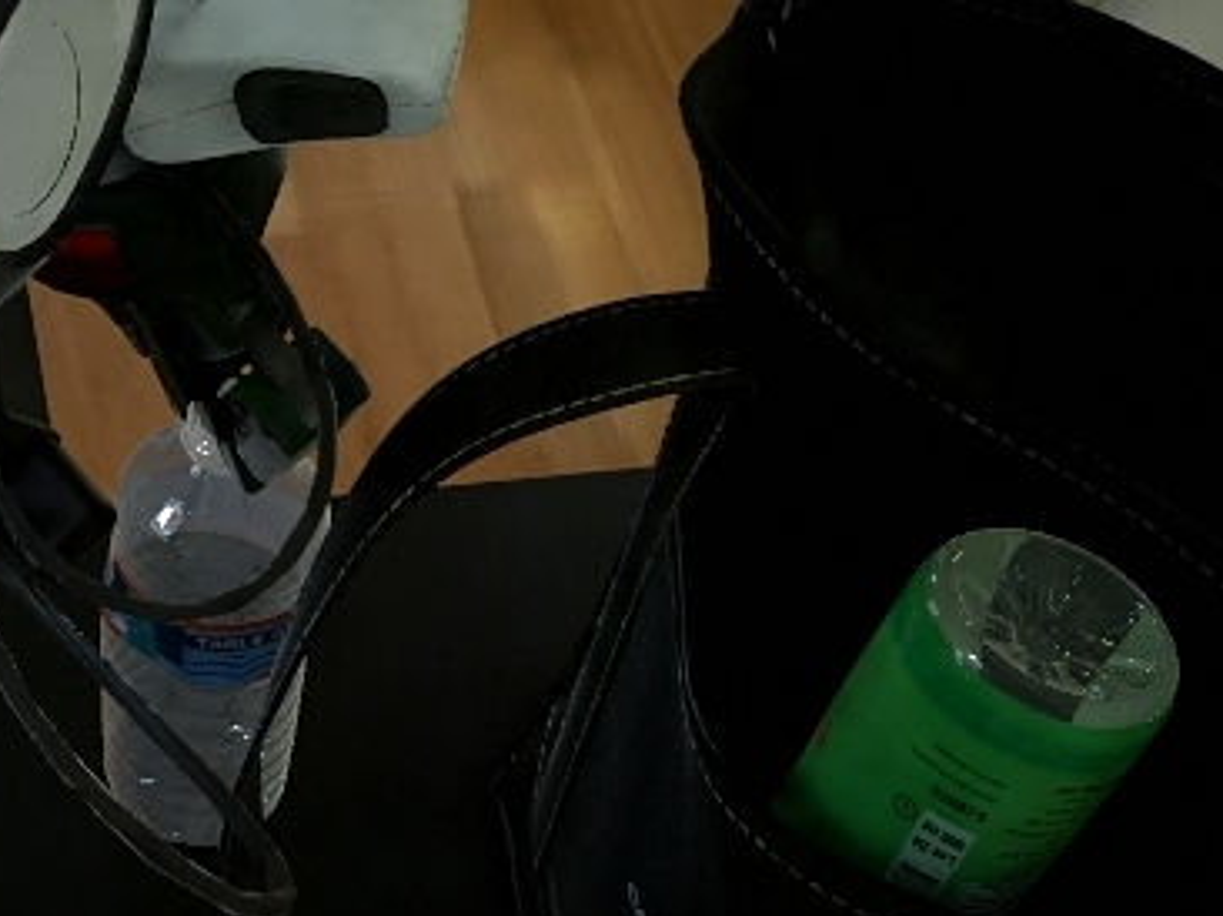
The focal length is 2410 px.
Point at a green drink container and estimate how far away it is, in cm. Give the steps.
Pixel: (1034, 620)
Endpoints: (869, 642), (1104, 798)
Span in pixels = √((1104 − 869)² + (798 − 642)²) = 282 px
Actual span ≈ 6.5 cm
Distance from the camera = focal length × actual span ÷ span in pixels = 2410 × 6.5 ÷ 282 = 55.5 cm
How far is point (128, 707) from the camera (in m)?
0.47
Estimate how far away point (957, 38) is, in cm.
67.9
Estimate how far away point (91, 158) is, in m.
0.42
